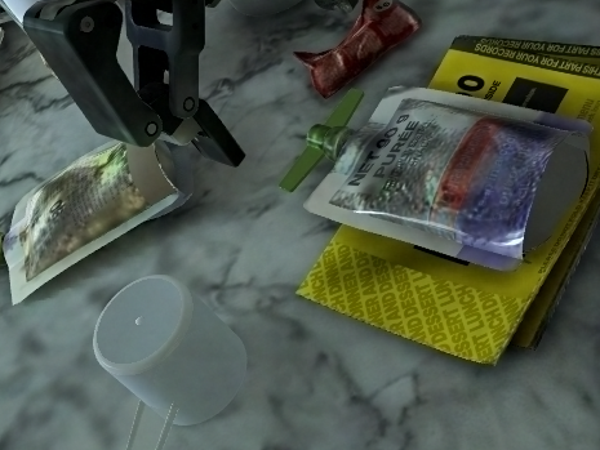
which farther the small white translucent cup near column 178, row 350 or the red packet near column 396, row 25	the red packet
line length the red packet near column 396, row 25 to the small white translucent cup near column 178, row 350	22 cm
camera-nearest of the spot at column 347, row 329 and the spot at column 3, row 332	the spot at column 347, row 329
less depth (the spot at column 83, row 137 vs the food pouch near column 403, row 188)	the food pouch near column 403, row 188
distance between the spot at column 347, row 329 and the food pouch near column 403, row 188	6 cm
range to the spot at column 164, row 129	34 cm
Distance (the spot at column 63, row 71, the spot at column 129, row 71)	17 cm
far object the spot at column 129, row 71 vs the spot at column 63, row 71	the spot at column 129, row 71
